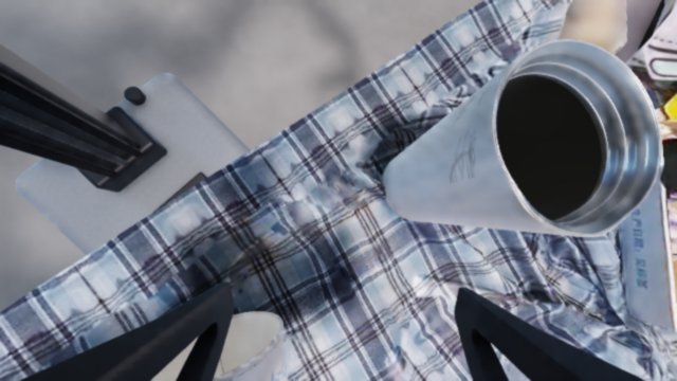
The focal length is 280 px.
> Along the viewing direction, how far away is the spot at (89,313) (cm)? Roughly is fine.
Roughly 22 centimeters from the viewpoint.
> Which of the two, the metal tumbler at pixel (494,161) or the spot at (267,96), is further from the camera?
I think the spot at (267,96).
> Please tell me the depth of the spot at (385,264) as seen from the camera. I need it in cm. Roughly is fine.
Its depth is about 27 centimeters.
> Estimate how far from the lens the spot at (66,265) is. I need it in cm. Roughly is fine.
Roughly 84 centimeters.
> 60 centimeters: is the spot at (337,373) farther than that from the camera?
No.
